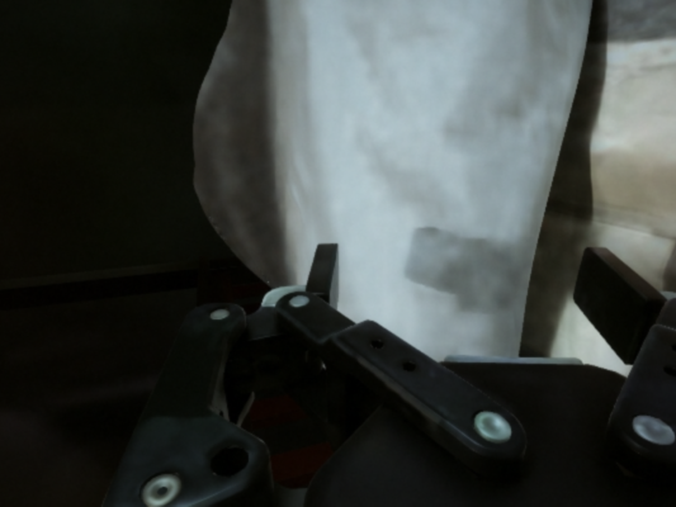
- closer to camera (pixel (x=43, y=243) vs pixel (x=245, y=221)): Pixel (x=245, y=221)
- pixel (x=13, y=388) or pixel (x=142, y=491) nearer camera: Pixel (x=142, y=491)
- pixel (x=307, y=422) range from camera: 1314 mm
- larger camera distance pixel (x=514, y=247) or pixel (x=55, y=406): Pixel (x=55, y=406)
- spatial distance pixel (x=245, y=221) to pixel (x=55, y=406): 1026 mm
